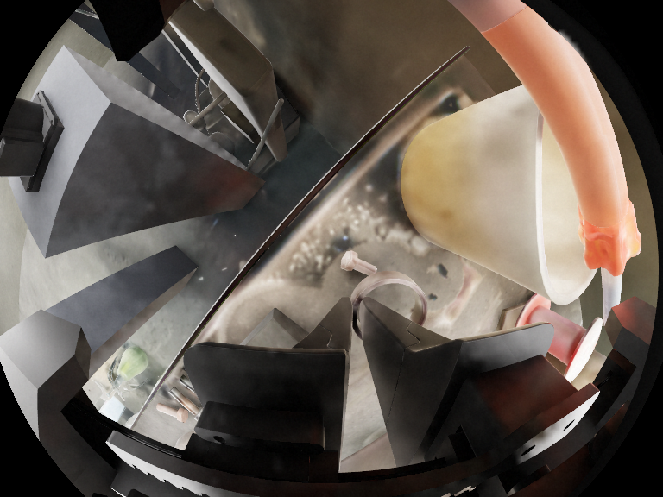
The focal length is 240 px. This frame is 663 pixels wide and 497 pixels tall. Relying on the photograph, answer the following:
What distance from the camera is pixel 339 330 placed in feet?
0.224

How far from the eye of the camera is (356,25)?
0.253 m

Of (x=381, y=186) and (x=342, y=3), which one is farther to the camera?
(x=342, y=3)

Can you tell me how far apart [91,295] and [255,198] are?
2.242ft

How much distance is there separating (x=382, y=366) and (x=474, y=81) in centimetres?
17.7

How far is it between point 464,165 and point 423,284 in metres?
0.086

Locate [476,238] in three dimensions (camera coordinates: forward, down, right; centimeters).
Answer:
(7.2, -0.3, 4.9)

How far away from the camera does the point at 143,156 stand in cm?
16.6

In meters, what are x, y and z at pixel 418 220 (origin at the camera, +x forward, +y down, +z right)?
(0.114, -0.014, 0.043)

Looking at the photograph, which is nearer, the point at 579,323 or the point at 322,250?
the point at 322,250

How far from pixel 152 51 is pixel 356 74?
46.34 inches

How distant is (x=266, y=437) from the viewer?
31 mm

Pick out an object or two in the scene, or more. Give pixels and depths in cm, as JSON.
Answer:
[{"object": "metal ring", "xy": [363, 286], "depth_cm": 10.2}]

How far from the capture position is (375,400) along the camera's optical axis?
153 millimetres

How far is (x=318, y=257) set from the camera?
125mm

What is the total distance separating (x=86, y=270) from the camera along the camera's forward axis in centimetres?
82.6

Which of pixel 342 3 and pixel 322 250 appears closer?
pixel 322 250

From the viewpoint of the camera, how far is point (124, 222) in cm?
20.4
